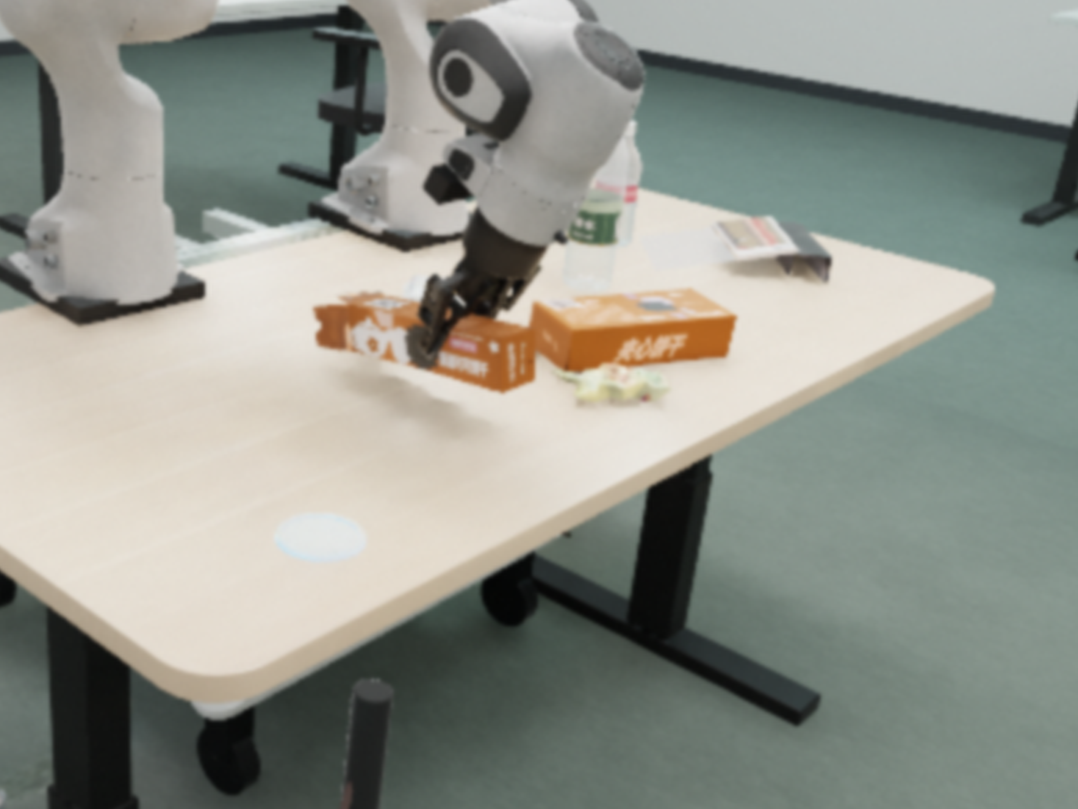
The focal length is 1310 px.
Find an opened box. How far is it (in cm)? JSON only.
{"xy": [494, 353], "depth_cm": 120.8}
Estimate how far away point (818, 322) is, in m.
1.605
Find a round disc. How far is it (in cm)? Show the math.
Pixel: (292, 533)
Opposite edges: (275, 537), (365, 537)
Size in the image = 365 - 275 = 90 px
Physical size ≈ 7.3 cm
Depth = focal length × physical size / size in the image = 1310 × 7.3 / 90 = 106.3 cm
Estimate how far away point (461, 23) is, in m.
1.100
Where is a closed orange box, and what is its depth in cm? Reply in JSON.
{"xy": [652, 336], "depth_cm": 143.0}
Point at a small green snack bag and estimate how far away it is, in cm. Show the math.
Pixel: (652, 380)
Opposite edges: (565, 382), (669, 382)
Size in the image = 669 - 565 = 104 px
Physical size ≈ 10.7 cm
Depth = focal length × physical size / size in the image = 1310 × 10.7 / 104 = 134.8 cm
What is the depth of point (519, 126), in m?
1.095
